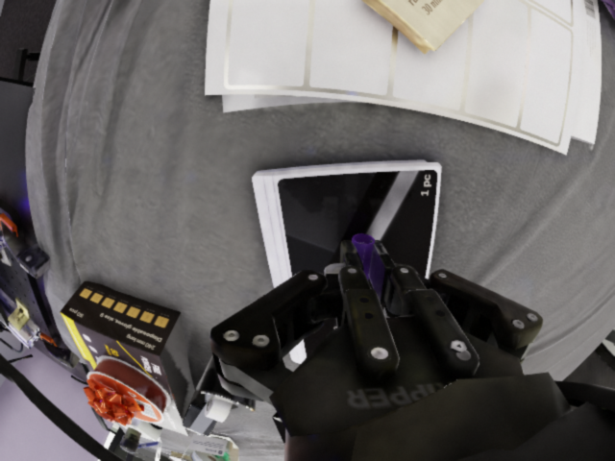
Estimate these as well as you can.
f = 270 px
Operator: Please report the distance between the lens and the spot at (x=204, y=278). Answer in inches.
Robot: 8.9 inches.
Operator: How far does the camera sit from the black box at pixel (x=130, y=336)? Answer in inches.
Robot: 8.2 inches.
Operator: Which is closer to the camera if you compare the red bow at pixel (x=119, y=406) and the spot at (x=581, y=306)?
Robot: The red bow at pixel (x=119, y=406).
Operator: Please report the distance between the lens and the spot at (x=524, y=381). Answer in inches.
Robot: 1.4 inches.
